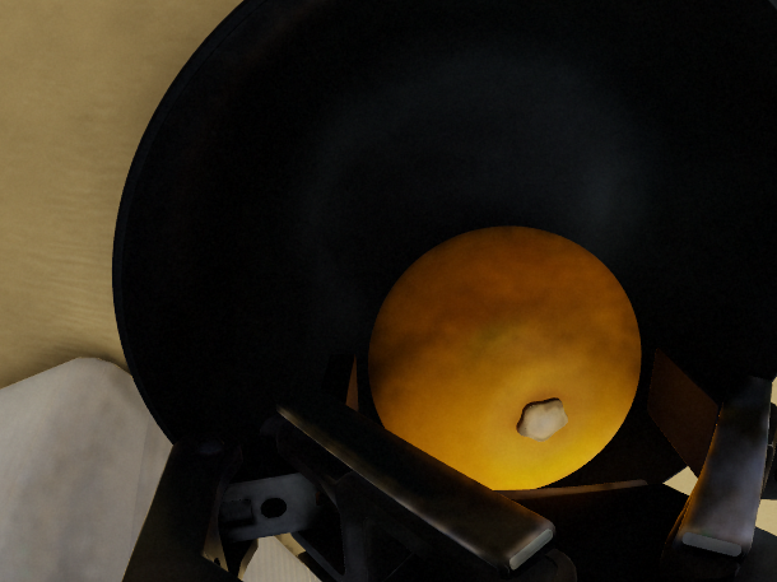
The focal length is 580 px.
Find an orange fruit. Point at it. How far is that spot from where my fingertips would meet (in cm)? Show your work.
Where the fingertips would meet: pixel (505, 365), depth ≈ 17.0 cm
Orange fruit: pixel (454, 334), depth ≈ 13.1 cm
Forward = object depth - fingertip depth = 13.1 - 17.0 = -3.9 cm
Right of the fingertips ≈ -1.9 cm
Down from the fingertips ≈ -1.3 cm
Distance = √(forward² + right² + down²) = √((-3.9)² + (-1.9)² + (-1.3)²) = 4.5 cm
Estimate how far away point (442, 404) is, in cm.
13.2
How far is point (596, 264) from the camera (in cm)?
14.3
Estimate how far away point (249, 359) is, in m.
0.158
